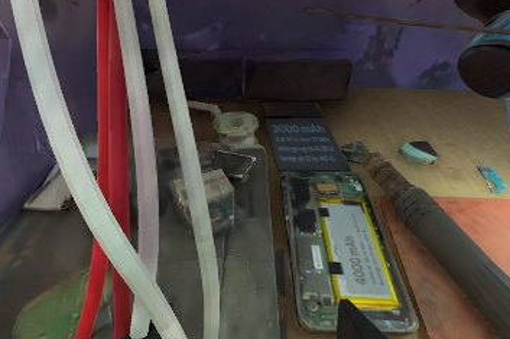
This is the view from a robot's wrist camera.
**What's the biggest dimension of the dark brown box near (286, 69)?**
6 in.

**Does a 1.9 in opening suffice to grasp the dark brown box near (286, 69) across its width?**
No.

**Which one's nearer, the dark brown box near (286, 69) or the opened phone near (340, 248)?**
The opened phone.

